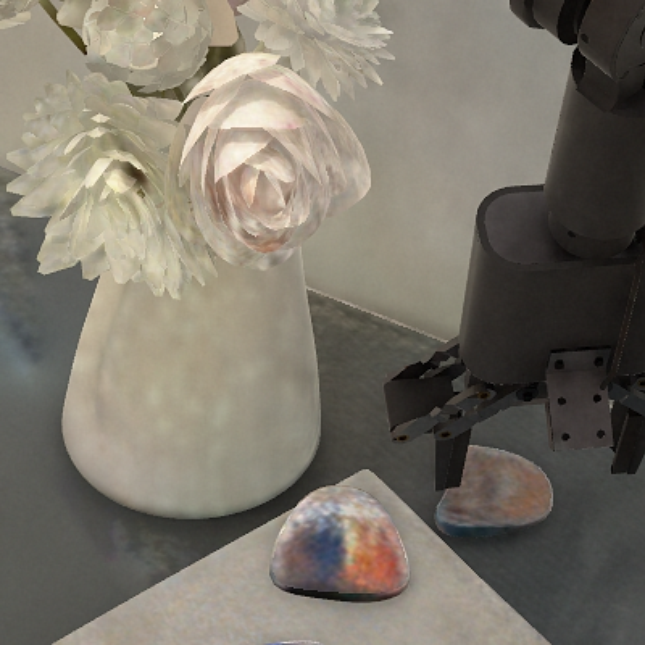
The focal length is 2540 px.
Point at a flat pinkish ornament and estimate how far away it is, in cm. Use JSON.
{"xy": [494, 482], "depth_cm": 126.2}
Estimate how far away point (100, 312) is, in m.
1.178
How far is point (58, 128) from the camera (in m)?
1.023
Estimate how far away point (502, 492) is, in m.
1.258
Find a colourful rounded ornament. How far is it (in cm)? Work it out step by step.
Location: (352, 536)
Endpoints: (274, 544), (402, 544)
Span in the image = 402 - 274 = 128 px
Actual span ≈ 5.7 cm
Depth = focal length · actual span / span in the image = 2540 · 5.7 / 128 = 113.1 cm
